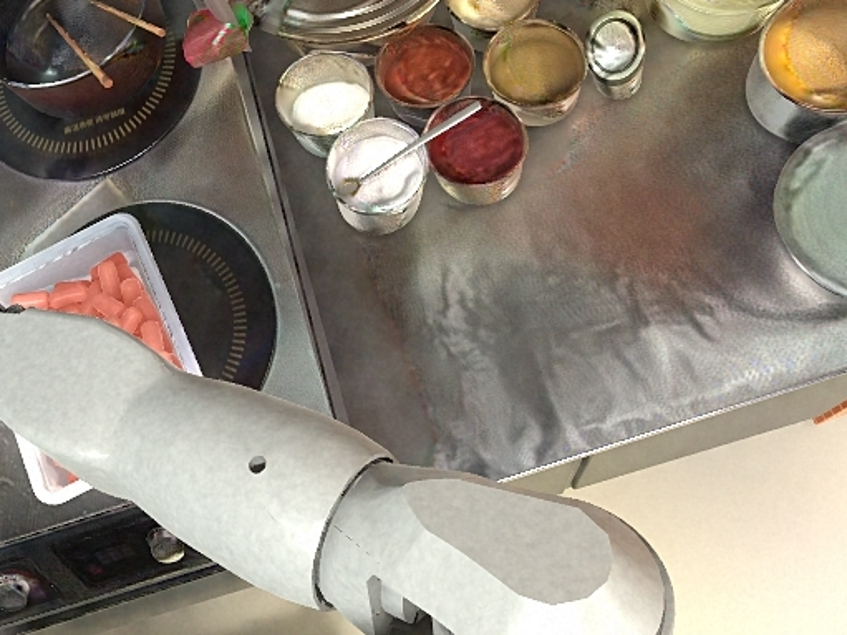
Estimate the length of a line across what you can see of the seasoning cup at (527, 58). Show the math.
Actual size ~ 12.6 cm
Edge pixels: (499, 30), (575, 105)
Size in pixels = sqrt((575 - 499)**2 + (105 - 30)**2) = 107 px
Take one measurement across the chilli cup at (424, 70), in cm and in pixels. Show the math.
Actual size ~ 11.7 cm
Edge pixels: (386, 97), (468, 42)
Size in pixels = sqrt((468 - 386)**2 + (97 - 42)**2) = 99 px
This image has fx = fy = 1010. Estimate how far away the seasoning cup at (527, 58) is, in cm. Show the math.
Distance from the camera = focal length * actual size / size in pixels = 1010 * 12.6 / 107 = 118.9 cm
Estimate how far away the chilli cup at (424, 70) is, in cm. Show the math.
Distance from the camera = focal length * actual size / size in pixels = 1010 * 11.7 / 99 = 119.4 cm
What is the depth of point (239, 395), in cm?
61.0
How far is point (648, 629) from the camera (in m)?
0.468
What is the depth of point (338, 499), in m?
0.551
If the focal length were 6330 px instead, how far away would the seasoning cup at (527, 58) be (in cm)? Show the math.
Distance from the camera = focal length * actual size / size in pixels = 6330 * 12.6 / 107 = 745.4 cm
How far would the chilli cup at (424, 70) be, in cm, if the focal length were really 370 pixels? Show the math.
Distance from the camera = focal length * actual size / size in pixels = 370 * 11.7 / 99 = 43.7 cm
